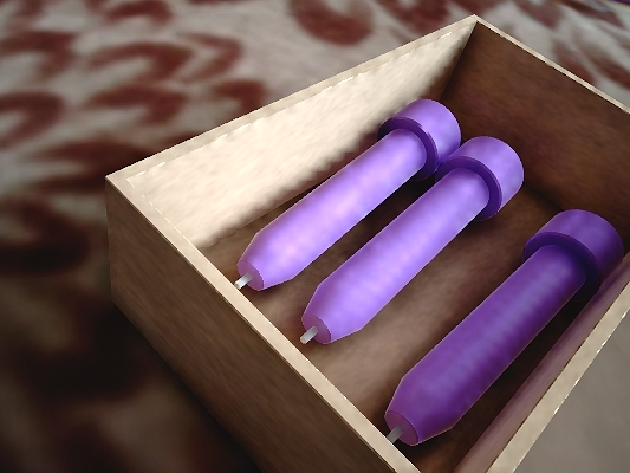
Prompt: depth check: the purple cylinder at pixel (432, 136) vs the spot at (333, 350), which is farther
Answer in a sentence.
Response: Between the purple cylinder at pixel (432, 136) and the spot at (333, 350), the object deeper in the scene is the purple cylinder at pixel (432, 136).

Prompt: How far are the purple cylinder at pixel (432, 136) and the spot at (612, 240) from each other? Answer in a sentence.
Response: The actual distance between the purple cylinder at pixel (432, 136) and the spot at (612, 240) is close to 6.1 centimeters.

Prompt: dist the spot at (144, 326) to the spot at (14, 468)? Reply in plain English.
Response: Straight-line distance, the spot at (144, 326) to the spot at (14, 468): 4.1 centimeters.

